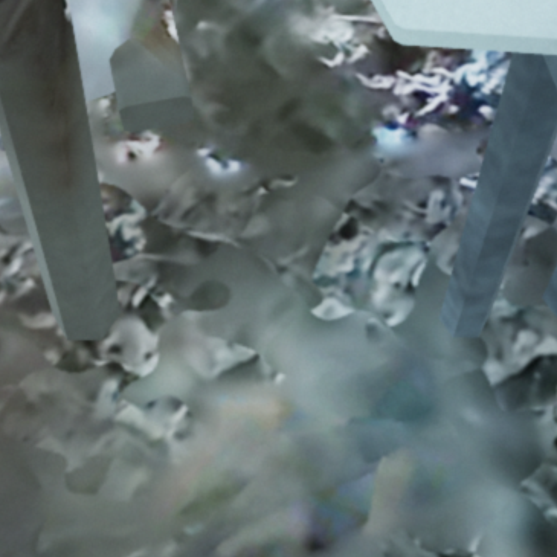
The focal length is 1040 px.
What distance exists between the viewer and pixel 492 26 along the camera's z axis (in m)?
0.517

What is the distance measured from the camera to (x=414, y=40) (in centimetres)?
52.3

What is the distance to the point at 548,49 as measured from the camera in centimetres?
51.9

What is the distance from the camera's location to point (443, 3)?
524mm

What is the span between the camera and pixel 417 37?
521mm
